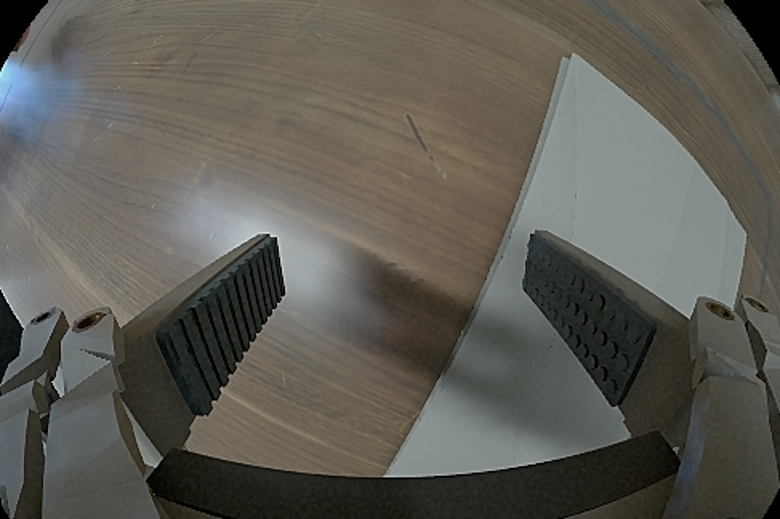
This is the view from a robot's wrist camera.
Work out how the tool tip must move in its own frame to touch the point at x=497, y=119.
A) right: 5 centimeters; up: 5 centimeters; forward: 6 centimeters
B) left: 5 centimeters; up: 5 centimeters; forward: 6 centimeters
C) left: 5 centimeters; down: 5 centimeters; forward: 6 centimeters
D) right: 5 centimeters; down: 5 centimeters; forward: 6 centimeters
A)
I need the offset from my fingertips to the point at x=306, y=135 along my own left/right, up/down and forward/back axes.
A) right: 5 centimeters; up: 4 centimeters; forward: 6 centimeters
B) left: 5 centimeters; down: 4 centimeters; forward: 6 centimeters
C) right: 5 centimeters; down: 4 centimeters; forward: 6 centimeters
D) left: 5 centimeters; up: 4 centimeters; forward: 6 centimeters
D)
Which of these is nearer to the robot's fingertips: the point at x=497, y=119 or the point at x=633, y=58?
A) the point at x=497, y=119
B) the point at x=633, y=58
A)
